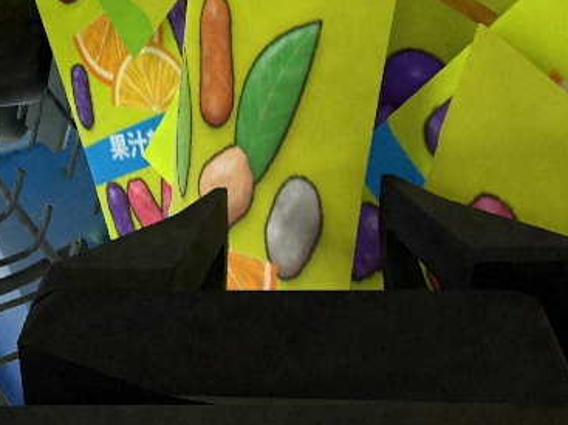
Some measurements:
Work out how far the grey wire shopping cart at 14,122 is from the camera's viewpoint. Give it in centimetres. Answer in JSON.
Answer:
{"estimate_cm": 46.1}
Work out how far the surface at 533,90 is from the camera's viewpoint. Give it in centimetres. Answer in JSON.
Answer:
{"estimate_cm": 15.8}
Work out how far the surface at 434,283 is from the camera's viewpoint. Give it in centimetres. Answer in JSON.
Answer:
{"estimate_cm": 19.1}
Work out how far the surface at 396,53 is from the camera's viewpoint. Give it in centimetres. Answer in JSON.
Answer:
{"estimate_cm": 19.6}
